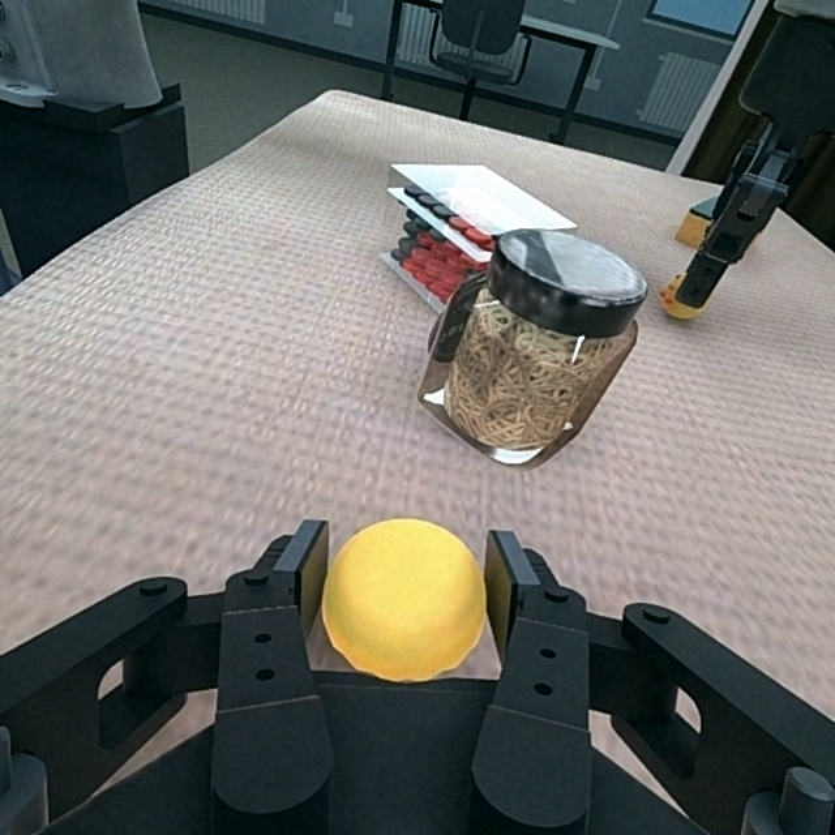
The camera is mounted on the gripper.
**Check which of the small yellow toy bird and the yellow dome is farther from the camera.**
the small yellow toy bird

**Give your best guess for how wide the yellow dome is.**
1.8 inches

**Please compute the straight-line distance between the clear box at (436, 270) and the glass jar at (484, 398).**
5.5 inches

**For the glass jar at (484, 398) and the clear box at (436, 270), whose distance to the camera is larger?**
the clear box

